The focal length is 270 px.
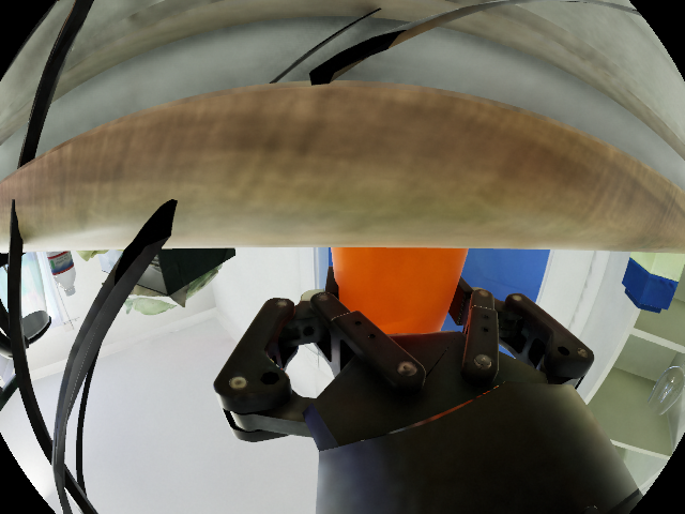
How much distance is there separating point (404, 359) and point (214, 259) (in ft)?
1.715

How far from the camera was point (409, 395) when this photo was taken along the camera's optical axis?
66 mm

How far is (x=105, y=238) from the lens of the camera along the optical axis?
31 mm

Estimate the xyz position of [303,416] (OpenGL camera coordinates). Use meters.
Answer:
(-0.011, -0.046, -0.067)

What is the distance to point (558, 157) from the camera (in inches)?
1.03

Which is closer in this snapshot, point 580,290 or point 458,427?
point 458,427

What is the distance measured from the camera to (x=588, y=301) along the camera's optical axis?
49.9 cm

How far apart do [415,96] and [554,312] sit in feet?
2.672

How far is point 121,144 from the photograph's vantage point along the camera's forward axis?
24mm

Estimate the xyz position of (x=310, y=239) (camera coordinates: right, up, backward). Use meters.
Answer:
(-0.004, 0.002, -0.033)

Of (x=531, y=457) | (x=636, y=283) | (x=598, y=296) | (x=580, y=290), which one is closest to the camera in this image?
(x=531, y=457)

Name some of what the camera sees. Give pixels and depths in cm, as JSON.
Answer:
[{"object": "water bottle", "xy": [64, 274], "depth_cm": 33.9}]

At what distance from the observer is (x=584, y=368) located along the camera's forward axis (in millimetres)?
65

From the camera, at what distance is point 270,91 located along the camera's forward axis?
0.024 meters

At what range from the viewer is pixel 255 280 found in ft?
6.063

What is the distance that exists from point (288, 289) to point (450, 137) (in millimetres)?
1555

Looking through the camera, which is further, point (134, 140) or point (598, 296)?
point (598, 296)
